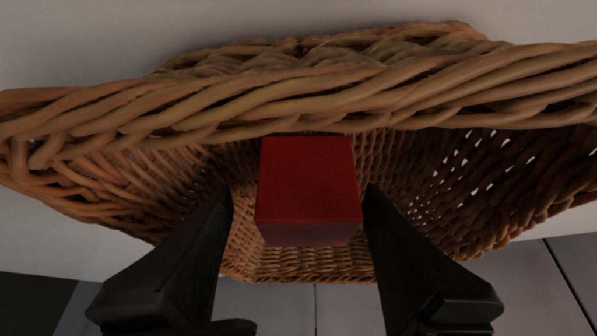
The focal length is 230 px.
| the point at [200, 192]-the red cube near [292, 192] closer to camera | The red cube near [292, 192] |
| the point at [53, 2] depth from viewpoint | 9.4 cm |
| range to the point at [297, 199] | 11.0 cm |
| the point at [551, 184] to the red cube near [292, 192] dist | 10.0 cm |
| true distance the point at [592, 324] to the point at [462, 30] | 43.5 cm |
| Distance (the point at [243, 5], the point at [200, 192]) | 10.9 cm |
